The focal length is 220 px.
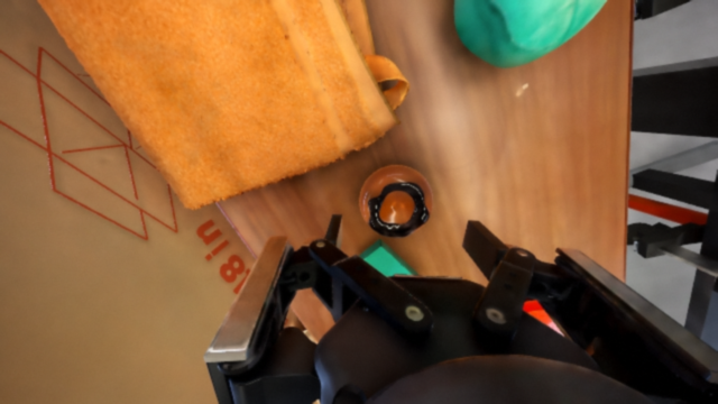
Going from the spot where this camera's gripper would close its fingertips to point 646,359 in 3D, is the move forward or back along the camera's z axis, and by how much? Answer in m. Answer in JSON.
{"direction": "back", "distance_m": 0.101}

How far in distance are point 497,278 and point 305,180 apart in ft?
0.518

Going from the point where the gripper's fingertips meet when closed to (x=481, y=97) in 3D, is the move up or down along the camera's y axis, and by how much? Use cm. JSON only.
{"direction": "up", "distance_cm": 9.3}

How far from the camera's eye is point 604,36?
0.152 meters

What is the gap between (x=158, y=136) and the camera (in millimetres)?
158

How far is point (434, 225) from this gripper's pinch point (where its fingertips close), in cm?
5.8

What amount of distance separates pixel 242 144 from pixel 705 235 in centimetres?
46.1

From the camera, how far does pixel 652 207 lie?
321 mm

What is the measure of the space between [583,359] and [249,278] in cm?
10.8

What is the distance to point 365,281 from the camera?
8.3 centimetres

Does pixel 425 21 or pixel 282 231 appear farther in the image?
pixel 282 231

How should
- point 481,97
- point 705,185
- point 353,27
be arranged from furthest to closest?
point 705,185 → point 481,97 → point 353,27

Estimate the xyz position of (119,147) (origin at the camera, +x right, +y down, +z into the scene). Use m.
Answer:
(-0.188, -0.043, 0.176)

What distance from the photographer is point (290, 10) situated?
0.435ft

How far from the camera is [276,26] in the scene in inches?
5.29

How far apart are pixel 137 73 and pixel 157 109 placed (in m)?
0.022

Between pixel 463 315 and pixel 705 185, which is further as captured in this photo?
pixel 705 185

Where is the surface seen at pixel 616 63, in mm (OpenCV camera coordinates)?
(181, -98, 158)

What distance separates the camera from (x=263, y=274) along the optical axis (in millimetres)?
85

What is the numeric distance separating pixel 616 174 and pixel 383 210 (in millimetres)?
199

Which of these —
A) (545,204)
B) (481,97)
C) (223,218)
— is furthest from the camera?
(223,218)

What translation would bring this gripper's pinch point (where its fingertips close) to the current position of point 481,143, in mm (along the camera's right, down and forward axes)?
(68, -62, 11)

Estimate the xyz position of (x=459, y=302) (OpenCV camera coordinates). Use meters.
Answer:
(0.037, 0.037, 0.083)

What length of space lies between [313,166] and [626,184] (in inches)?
10.37

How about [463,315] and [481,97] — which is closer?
[463,315]

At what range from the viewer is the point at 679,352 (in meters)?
0.063

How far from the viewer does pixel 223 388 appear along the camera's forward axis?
62mm
